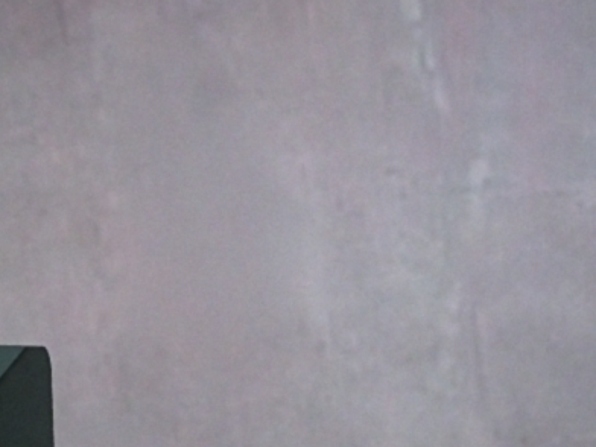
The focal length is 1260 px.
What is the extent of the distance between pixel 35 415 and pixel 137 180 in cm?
29.2

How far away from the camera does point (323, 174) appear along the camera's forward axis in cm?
42.7

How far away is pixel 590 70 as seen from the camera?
41.1 cm

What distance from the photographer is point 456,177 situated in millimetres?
422

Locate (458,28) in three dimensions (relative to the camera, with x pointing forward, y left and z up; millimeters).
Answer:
(413, -53, 65)

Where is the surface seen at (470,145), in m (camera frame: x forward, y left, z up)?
(0.420, -0.058, 0.026)

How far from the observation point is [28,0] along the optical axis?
426 millimetres

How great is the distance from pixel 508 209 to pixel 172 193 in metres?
0.12

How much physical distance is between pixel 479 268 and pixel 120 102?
0.440ft

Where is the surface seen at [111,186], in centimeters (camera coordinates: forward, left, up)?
(43.5, 6.3, 1.3)

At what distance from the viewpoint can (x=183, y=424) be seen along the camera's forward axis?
0.45 metres

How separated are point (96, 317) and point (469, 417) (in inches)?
5.26

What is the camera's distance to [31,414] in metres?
0.14

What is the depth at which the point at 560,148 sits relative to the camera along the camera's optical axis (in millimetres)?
417

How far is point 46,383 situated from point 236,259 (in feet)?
0.94

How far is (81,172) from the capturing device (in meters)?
0.43

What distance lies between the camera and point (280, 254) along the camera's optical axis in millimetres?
433

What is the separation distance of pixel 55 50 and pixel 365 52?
10.5 centimetres
